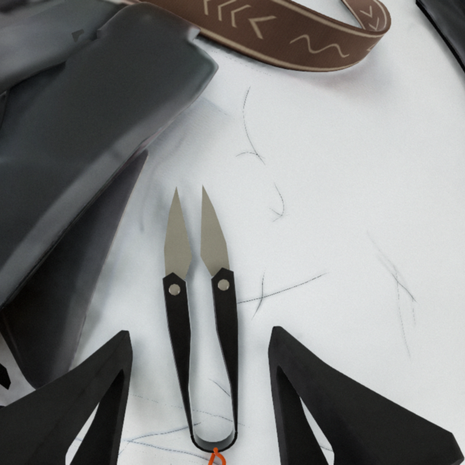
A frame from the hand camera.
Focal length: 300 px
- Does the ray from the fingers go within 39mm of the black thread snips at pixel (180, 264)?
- Yes
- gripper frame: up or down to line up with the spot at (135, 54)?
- The gripper should go up.
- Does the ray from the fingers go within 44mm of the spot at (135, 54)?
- No
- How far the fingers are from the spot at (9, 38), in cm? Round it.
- Close to 14cm.
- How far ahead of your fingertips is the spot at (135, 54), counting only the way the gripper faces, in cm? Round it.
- Approximately 5cm.
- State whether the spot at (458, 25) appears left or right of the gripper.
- Right, judging by the image.
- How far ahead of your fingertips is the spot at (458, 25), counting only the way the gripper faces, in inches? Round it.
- About 3in along the axis.
